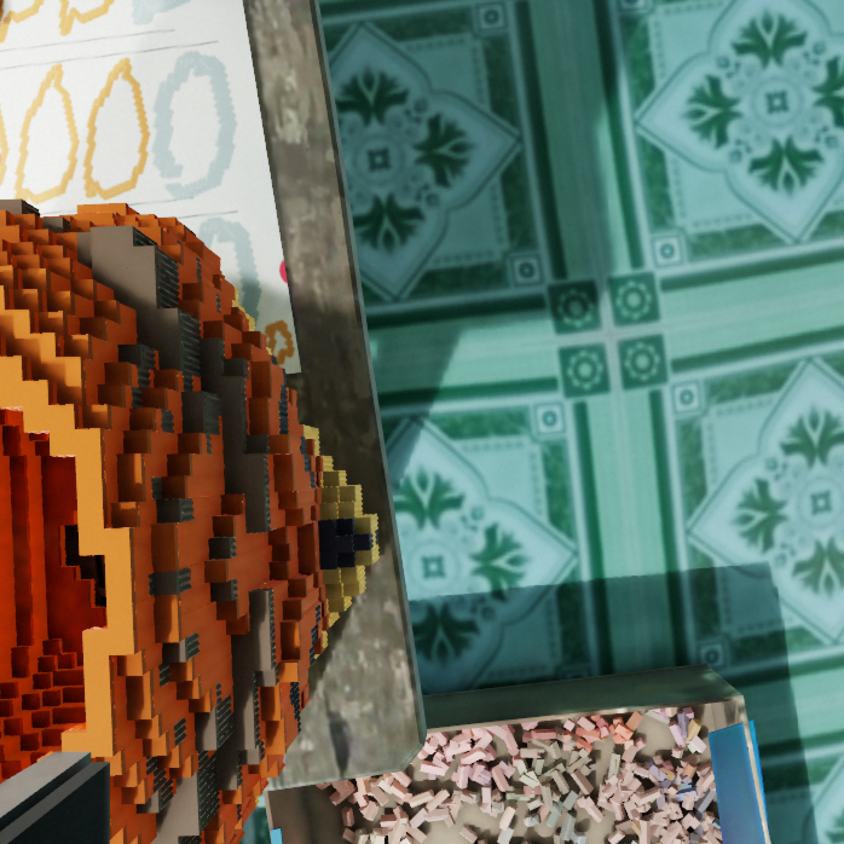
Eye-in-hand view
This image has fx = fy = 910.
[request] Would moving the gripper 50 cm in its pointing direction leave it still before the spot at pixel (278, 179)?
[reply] nope
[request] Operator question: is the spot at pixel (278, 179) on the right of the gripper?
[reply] nope
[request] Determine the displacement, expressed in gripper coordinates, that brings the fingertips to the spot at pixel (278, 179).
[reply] left 8.7 cm, then up 16.7 cm, then forward 29.8 cm
